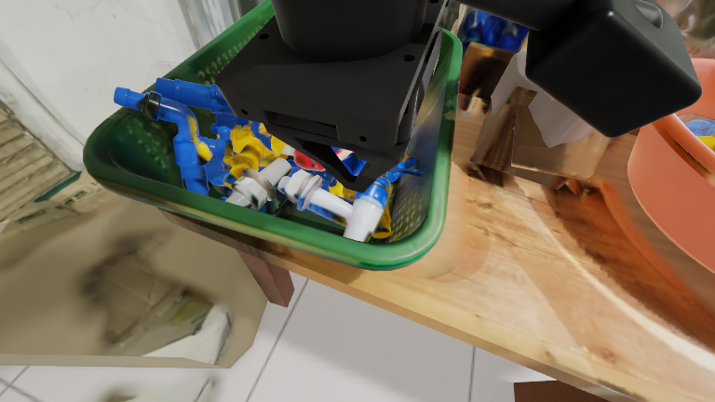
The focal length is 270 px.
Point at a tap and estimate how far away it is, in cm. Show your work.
Pixel: (370, 218)
Endpoints: (291, 201), (384, 210)
Span in the image = √((384 - 291)² + (210 - 201)²) = 93 px
True span ≈ 8.3 cm
Distance from the camera = focal length × true span / span in the image = 270 × 8.3 / 93 = 24.1 cm
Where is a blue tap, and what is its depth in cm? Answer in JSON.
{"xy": [202, 151], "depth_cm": 24.6}
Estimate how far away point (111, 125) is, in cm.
21.4
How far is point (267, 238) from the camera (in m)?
0.18
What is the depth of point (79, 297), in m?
0.38
